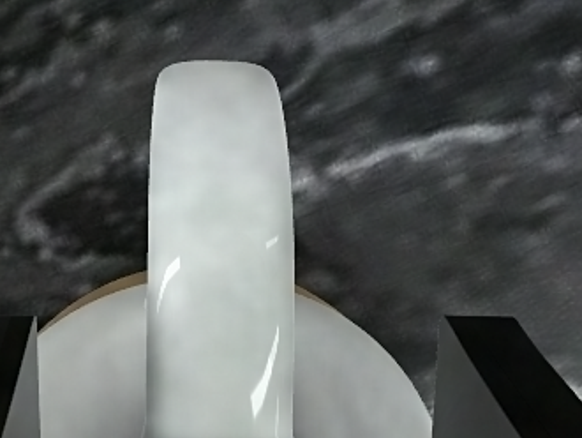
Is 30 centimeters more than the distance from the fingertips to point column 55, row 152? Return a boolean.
True

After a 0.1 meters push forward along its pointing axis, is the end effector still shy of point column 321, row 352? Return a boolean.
False

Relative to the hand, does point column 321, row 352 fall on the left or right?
Right

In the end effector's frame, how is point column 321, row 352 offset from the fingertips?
1.6 centimeters right, then 1.5 centimeters down, then 5.0 centimeters forward

